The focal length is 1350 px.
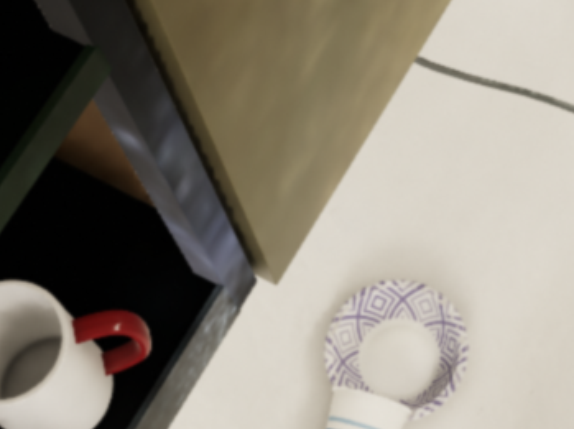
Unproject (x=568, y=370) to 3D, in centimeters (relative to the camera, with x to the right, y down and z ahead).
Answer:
(30.9, 17.2, 146.9)

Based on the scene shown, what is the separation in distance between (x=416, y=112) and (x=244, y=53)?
36.99 inches

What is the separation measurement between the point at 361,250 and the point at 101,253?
0.72 meters

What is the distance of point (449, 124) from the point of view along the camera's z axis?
161.1 cm

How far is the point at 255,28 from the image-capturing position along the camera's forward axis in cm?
70.2

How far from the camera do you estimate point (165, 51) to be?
2.096ft

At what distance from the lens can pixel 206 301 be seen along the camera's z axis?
850 mm

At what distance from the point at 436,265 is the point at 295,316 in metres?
0.17

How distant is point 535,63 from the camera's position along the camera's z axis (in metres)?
1.63

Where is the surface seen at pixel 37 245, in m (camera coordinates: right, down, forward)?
(-0.161, 0.020, 0.884)

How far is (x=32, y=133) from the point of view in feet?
1.88

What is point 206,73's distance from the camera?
673 mm

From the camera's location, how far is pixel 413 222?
61.69 inches

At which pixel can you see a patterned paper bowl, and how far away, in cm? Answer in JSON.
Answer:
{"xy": [370, 329], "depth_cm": 151.6}
